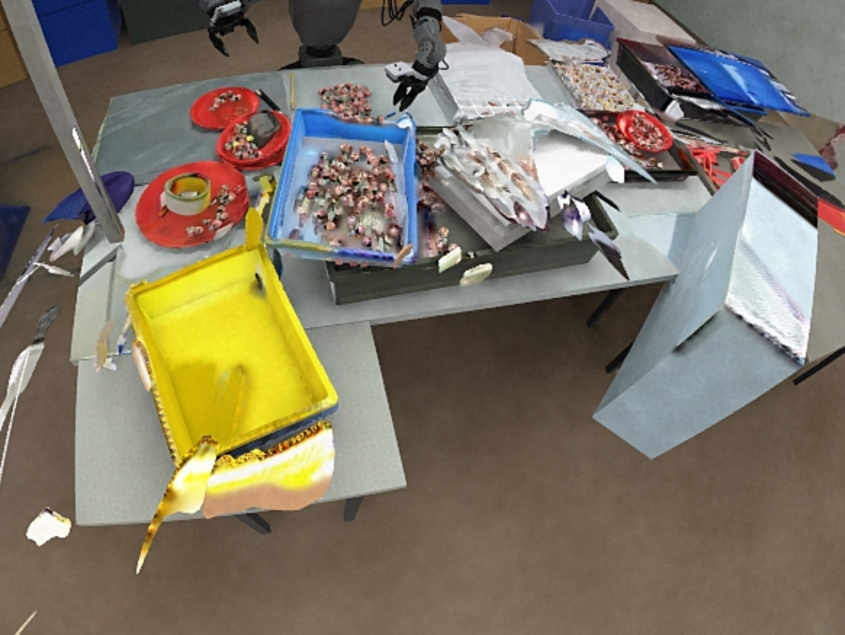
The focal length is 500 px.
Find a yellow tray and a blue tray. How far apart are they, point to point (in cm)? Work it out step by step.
Yellow tray: at (203, 374), depth ~ 80.2 cm
Blue tray: at (324, 183), depth ~ 90.6 cm
Gap in the image plane ~ 39.6 cm
Depth gap = 90.6 - 80.2 = 10.4 cm
Distance = sqrt(gap in the image plane**2 + depth gap**2) = sqrt(39.6**2 + 10.4**2) = 40.9 cm
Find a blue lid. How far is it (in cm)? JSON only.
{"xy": [720, 67], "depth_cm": 145.5}
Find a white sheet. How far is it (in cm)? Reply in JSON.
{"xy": [481, 67], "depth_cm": 136.8}
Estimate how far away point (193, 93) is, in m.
1.28
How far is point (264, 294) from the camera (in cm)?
88.3
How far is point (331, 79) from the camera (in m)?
1.33
